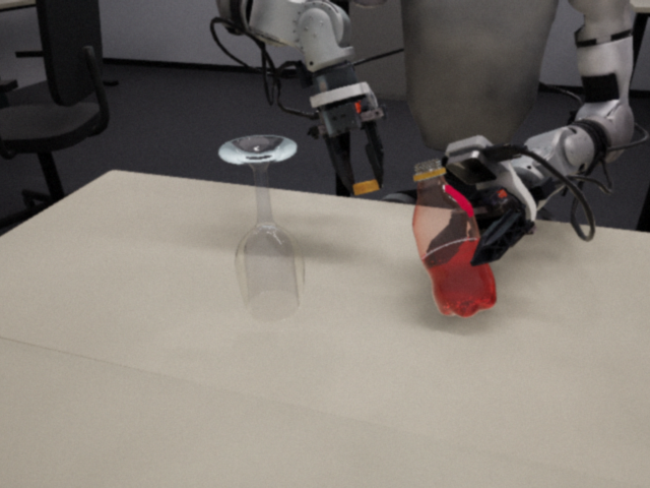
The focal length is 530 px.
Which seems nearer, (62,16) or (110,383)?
(110,383)

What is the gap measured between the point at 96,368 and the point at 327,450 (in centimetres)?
23.2

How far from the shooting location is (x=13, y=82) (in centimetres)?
180.4

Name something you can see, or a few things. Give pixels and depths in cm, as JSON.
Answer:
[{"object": "bottle", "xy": [445, 245], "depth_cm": 49.2}, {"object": "wine glass", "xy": [267, 255], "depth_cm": 49.8}]

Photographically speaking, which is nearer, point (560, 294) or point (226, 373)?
point (226, 373)

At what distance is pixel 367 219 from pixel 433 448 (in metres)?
0.375

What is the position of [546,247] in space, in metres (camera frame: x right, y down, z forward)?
(0.275, 0.004, 0.644)

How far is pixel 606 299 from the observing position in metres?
0.551

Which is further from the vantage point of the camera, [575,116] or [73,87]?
[73,87]

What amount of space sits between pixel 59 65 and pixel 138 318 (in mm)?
1659

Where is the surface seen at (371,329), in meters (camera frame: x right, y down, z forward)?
(0.046, 0.085, 0.522)

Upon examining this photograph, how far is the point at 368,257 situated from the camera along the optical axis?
637mm

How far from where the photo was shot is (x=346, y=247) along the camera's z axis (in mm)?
659

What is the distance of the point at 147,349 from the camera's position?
51.0 cm

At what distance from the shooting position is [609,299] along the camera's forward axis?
55.0 cm

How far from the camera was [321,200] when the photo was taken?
77.5cm

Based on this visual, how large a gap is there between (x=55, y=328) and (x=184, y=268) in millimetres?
149

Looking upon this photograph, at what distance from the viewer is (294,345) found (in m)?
0.507
